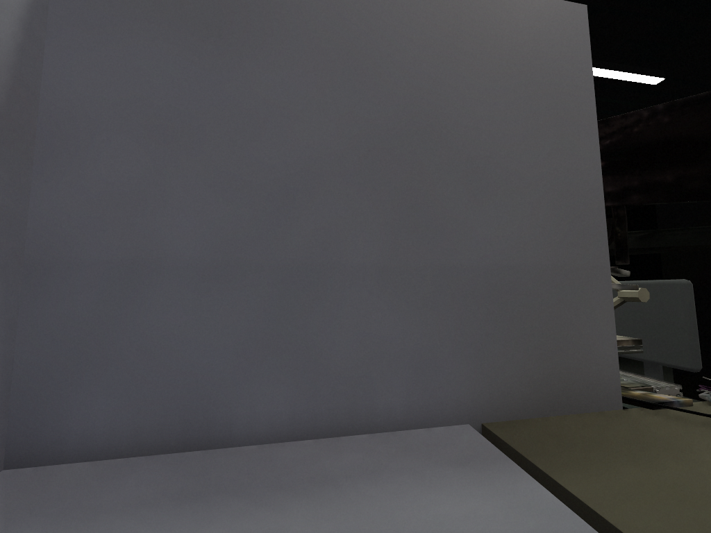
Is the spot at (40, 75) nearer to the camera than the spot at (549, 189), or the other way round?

The spot at (40, 75).

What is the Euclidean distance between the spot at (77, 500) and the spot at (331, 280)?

16.6 inches.

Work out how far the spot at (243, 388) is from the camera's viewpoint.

17.6 inches.

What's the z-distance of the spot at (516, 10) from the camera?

23.9 inches.

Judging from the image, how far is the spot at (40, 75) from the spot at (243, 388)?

23.5 inches.

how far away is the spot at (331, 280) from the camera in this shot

19.1 inches.

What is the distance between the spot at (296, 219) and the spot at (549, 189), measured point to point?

21.1 inches.

